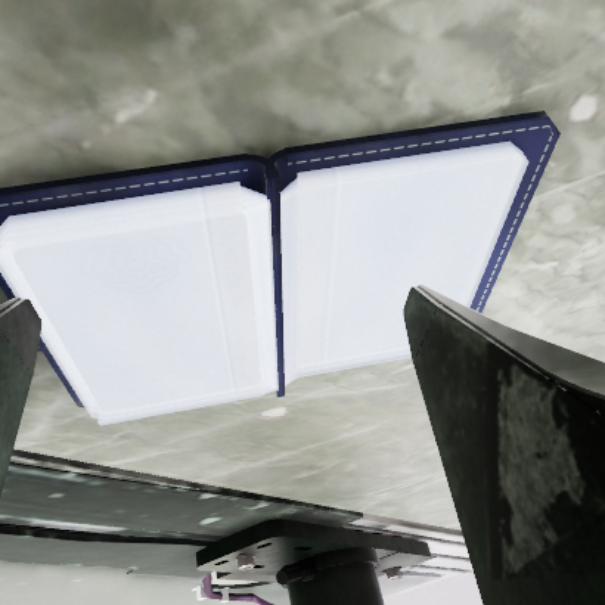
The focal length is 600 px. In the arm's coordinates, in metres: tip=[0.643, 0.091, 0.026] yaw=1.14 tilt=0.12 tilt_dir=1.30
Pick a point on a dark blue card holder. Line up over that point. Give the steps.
Dark blue card holder: at (335, 261)
Where the gripper would land: (215, 260)
Gap right in the image ≈ 0.032 m
Gap up in the image ≈ -0.013 m
Image right, in the arm's axes = (cos(yaw), sin(yaw)) = (cos(1.14), sin(1.14)) = (0.418, 0.909)
Image up, in the arm's axes = (-sin(yaw), cos(yaw)) = (-0.909, 0.418)
Move = gap right * image right + gap up * image up = 0.032 * (0.418, 0.909) + (-0.013) * (-0.909, 0.418) = (0.025, 0.024) m
New position = tip + move = (0.643, 0.091) + (0.025, 0.024) = (0.668, 0.115) m
Distance to move = sqrt(0.025^2 + 0.024^2) = 0.035 m
Lined up before the move (within 0.02 m)? 0.035 >= 0.02, so no
